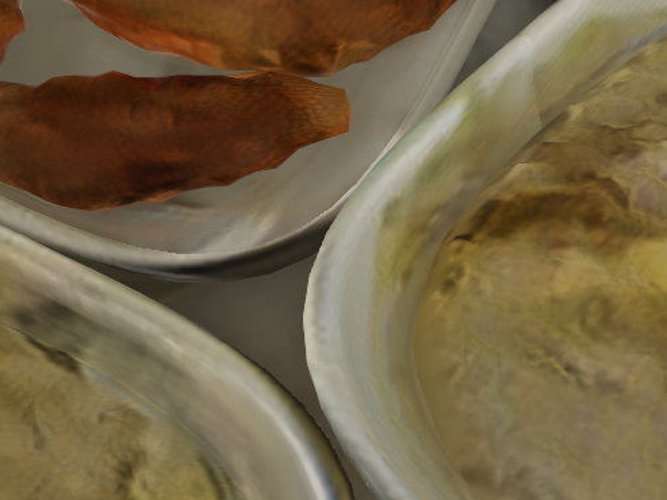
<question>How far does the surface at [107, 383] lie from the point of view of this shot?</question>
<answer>around 136 mm</answer>
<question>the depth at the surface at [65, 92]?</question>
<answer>around 152 mm</answer>
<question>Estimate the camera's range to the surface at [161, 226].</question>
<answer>around 155 mm</answer>
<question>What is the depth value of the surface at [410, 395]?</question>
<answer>around 137 mm</answer>
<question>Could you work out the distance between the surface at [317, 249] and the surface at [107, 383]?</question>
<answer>around 44 mm</answer>
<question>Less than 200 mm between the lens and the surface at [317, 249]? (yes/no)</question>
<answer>yes</answer>
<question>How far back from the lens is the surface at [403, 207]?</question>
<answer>around 134 mm</answer>
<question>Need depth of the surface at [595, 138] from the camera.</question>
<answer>around 130 mm</answer>
